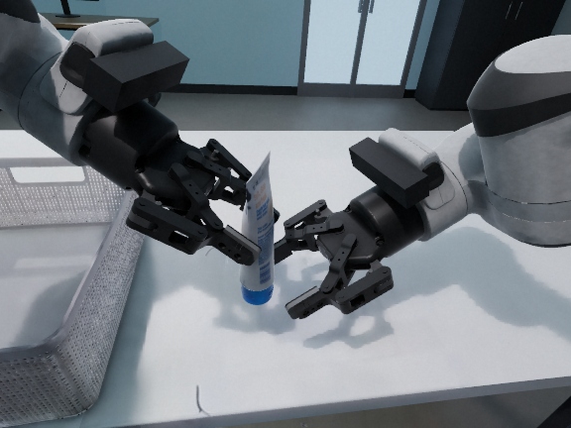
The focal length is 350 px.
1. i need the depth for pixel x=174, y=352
401 millimetres
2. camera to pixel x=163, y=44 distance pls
287 millimetres
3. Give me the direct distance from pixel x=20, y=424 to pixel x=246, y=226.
296 millimetres
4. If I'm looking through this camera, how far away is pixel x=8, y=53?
238 millimetres
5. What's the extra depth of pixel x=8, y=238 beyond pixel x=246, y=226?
253 millimetres
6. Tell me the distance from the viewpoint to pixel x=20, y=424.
326 millimetres
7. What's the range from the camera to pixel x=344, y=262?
345 millimetres
